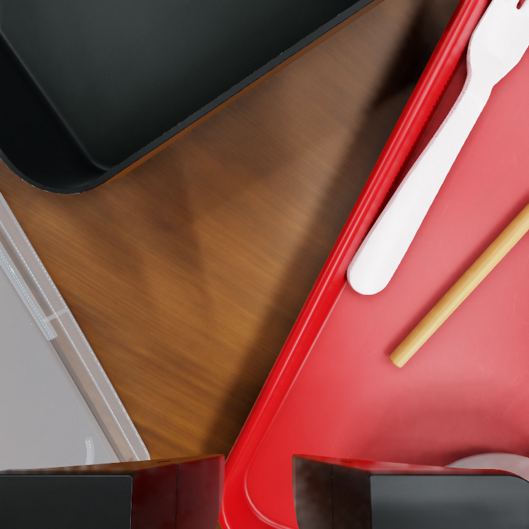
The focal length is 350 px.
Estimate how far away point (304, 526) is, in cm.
9.5
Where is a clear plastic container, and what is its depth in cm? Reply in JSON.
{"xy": [70, 347], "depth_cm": 18.4}
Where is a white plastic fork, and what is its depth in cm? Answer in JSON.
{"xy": [420, 186], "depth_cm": 15.5}
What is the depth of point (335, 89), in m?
0.16
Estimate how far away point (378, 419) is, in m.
0.19
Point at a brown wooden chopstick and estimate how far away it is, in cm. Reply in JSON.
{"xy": [470, 279], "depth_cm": 16.7}
